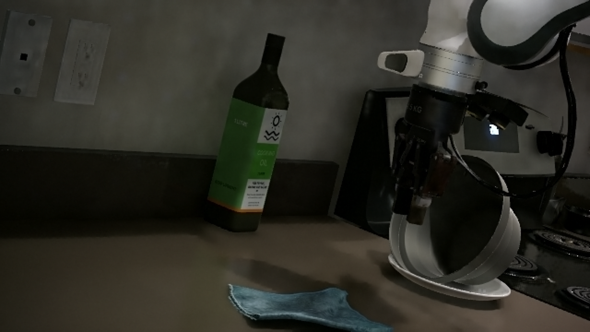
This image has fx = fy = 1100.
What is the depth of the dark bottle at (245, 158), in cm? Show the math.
True span: about 30.3 cm
Edge pixels: (228, 230), (273, 47)
Apparent span = sqrt((273 - 228)^2 + (230 - 47)^2) = 188 px
Distance = focal length * true span / apparent span = 1100 * 30.3 / 188 = 177.3 cm
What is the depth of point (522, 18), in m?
1.26
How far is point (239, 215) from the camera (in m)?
1.77
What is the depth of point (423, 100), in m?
1.41
